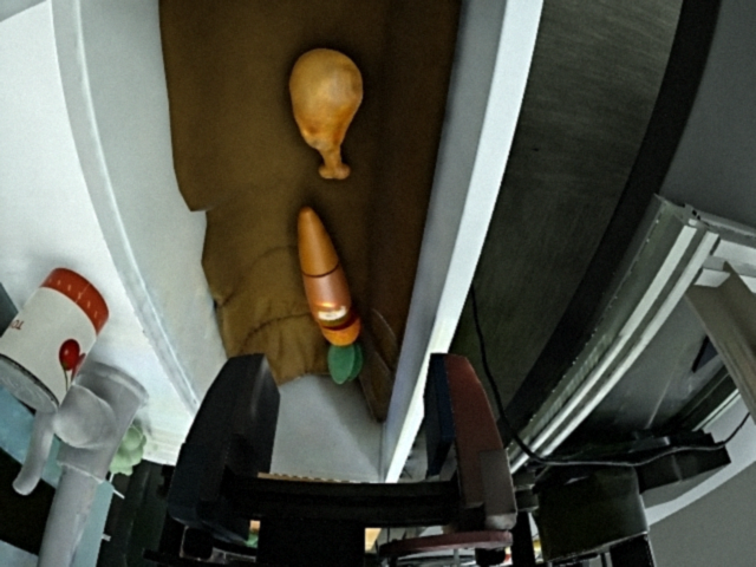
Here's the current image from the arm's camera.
Fingers closer to pixel 729,137 or the brown chicken drumstick at 313,90? Return JSON. -> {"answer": "brown chicken drumstick at 313,90"}
Determine the left-right offset of the orange carrot at 336,308 from the fingertips. [cm] Return JSON. Count right as positive. -> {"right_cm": -2.4}
The orange carrot at 336,308: still ahead of the fingertips after they advance 9 centimetres in the direction they face? Return JSON. -> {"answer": true}
sideways offset pixel 330,262 vs gripper
[cm] Return JSON. Positive means right. -> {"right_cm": -2.5}
Depth to pixel 288,167, please. [cm] Return JSON. -> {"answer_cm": 25.2}
